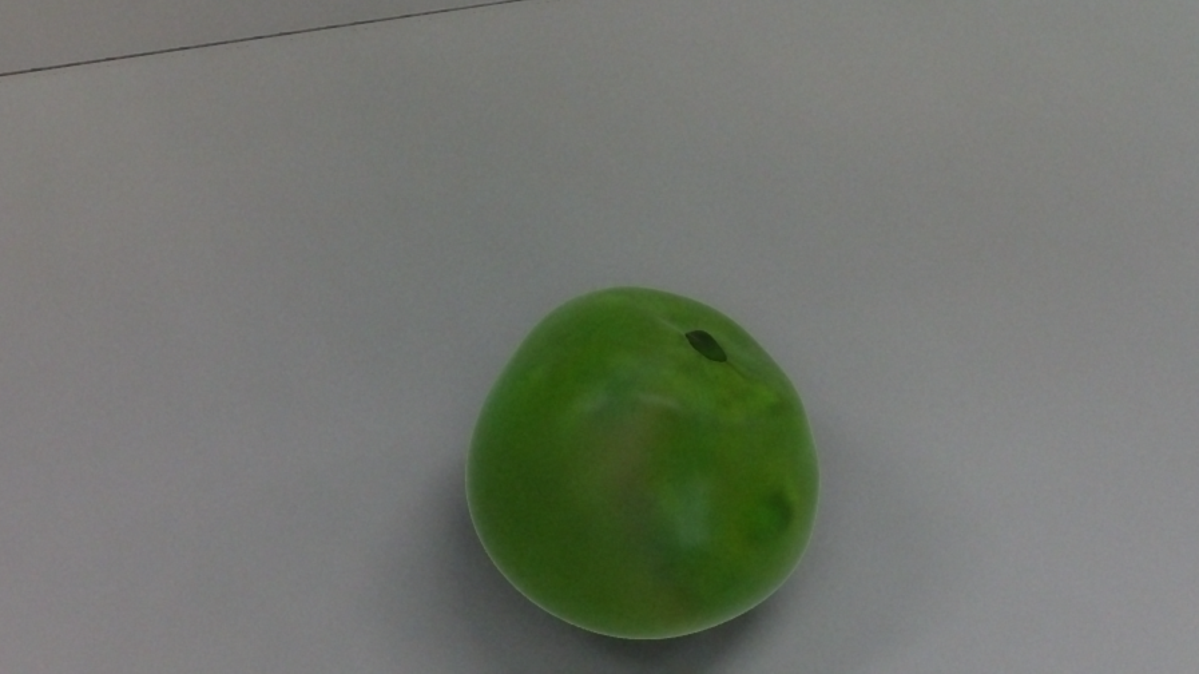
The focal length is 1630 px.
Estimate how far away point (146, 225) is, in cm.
50.2
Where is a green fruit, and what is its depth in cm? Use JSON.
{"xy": [683, 452], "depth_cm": 35.6}
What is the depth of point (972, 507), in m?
0.430
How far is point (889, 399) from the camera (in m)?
0.454
